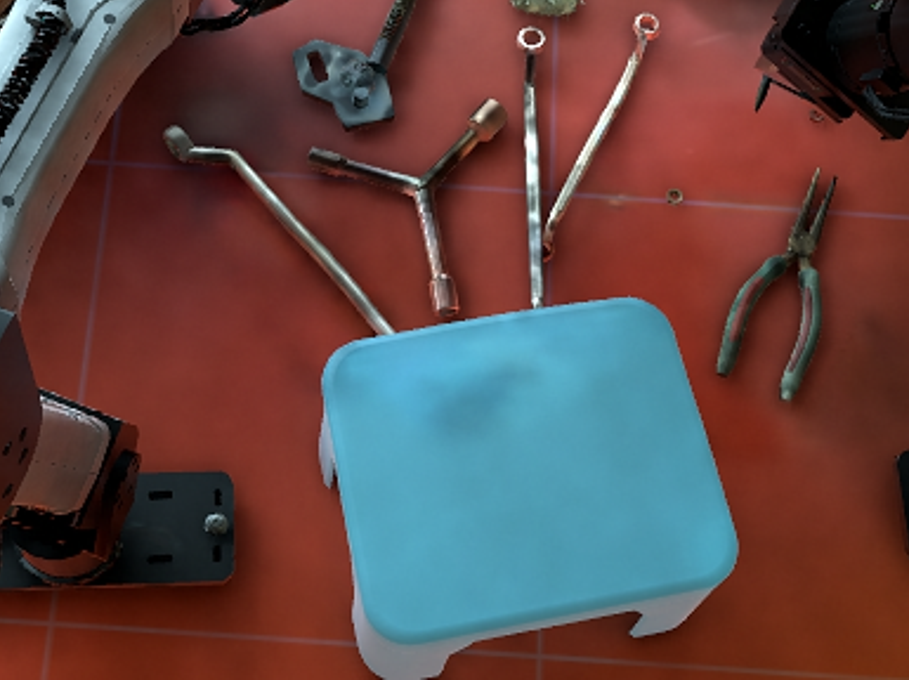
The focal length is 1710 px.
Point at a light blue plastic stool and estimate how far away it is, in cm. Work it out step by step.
Pixel: (435, 440)
Opposite edges: (344, 518), (710, 446)
Size in the image = sqrt((710 - 344)**2 + (518 - 446)**2) = 373 px
Real size ~ 21.1 cm
Distance = focal length * real size / size in the image = 1710 * 21.1 / 373 = 96.7 cm
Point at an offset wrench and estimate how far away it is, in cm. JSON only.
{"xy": [530, 152], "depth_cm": 117.4}
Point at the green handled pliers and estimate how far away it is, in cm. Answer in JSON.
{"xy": [811, 298], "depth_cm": 114.1}
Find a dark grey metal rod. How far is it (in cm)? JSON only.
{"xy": [367, 102], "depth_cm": 118.3}
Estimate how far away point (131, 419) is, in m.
1.110
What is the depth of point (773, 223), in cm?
117.4
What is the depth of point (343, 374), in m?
0.982
